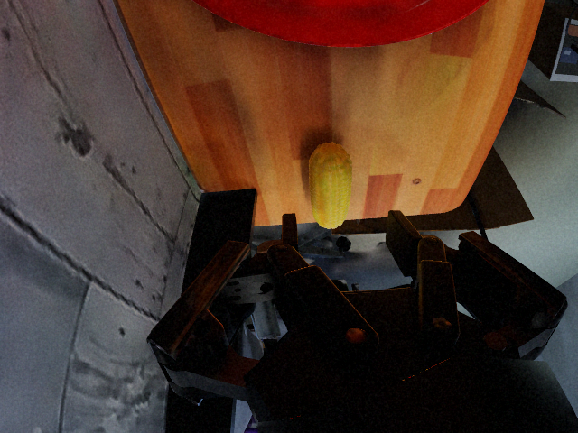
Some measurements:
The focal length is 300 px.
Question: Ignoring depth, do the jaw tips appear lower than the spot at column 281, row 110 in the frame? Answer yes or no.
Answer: Yes.

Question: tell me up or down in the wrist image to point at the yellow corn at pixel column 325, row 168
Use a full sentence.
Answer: To be aimed dead at the yellow corn at pixel column 325, row 168, I should move in my camera view up.

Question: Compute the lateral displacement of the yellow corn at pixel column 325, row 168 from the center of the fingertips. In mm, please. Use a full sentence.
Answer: The lateral move that lines the hand up with the yellow corn at pixel column 325, row 168 is 7 millimetres to the left.

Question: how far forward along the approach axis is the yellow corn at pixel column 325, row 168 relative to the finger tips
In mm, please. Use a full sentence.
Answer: Along the gripper's pointing direction, the yellow corn at pixel column 325, row 168 lies ahead of the fingertips by 30 millimetres.

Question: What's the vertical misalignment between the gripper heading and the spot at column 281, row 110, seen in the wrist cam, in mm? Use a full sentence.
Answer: According to the wrist camera, the spot at column 281, row 110 sits relative to the claw's center line at 62 millimetres up.

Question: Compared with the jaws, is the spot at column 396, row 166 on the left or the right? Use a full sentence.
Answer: With respect to the fingers, the spot at column 396, row 166 is located on the right.

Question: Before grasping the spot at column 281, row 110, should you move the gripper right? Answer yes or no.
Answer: No

